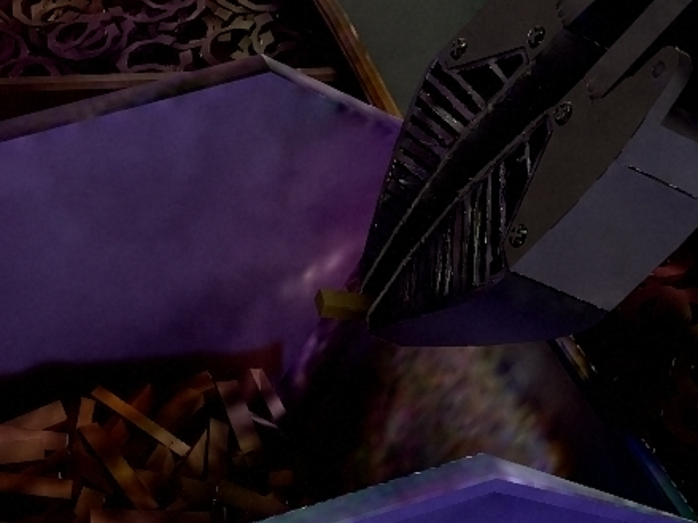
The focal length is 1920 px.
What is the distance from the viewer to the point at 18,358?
0.456m

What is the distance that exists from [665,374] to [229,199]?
0.411 ft

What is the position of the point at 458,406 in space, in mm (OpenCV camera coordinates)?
(26, 34, 453)

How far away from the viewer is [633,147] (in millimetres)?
349

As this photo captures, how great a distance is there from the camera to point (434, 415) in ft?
1.500

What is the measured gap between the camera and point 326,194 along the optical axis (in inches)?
18.33

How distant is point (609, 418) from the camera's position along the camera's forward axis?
0.422m

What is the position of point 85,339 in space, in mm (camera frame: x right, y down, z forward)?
(-64, 19, 460)

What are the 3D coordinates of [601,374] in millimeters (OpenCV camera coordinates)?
(65, 29, 495)

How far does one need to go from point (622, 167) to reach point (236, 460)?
0.473 feet

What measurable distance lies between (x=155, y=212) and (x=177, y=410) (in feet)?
0.169

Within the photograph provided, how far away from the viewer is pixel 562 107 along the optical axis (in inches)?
14.39

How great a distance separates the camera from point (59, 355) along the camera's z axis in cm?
46.0

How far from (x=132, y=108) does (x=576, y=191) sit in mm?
115

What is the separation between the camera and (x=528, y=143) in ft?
1.219

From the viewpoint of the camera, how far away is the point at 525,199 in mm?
367
